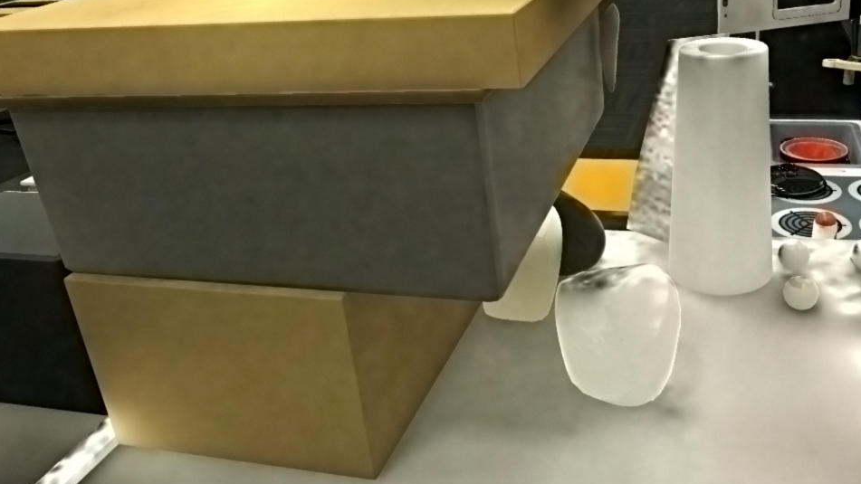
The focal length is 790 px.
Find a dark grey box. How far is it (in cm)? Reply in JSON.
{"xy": [205, 177], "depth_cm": 42.2}
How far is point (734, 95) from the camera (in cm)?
57.6
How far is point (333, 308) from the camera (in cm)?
42.9
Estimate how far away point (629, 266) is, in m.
0.541
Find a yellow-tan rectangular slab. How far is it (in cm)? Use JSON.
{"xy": [429, 20], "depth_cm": 35.6}
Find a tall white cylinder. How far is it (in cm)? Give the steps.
Pixel: (703, 137)
Edge pixels: (695, 37), (700, 292)
Apparent size = sqrt((700 - 695)^2 + (292 - 37)^2) = 255 px
True size: about 20.3 cm
Depth = focal length * true size / apparent size = 790 * 20.3 / 255 = 62.9 cm
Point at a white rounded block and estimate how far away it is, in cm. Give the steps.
Pixel: (643, 322)
Edge pixels: (612, 267), (630, 406)
Apparent size = sqrt((630 - 612)^2 + (406 - 267)^2) = 140 px
True size: about 9.2 cm
Depth = focal length * true size / apparent size = 790 * 9.2 / 140 = 51.9 cm
